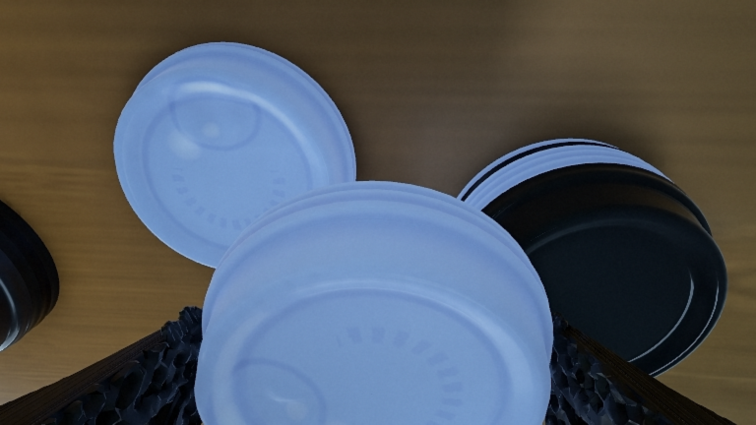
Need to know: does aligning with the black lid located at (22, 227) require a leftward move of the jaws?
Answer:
yes
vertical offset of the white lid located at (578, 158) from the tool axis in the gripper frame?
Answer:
up: 3.4 cm
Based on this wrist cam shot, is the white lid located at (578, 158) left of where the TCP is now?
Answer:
no
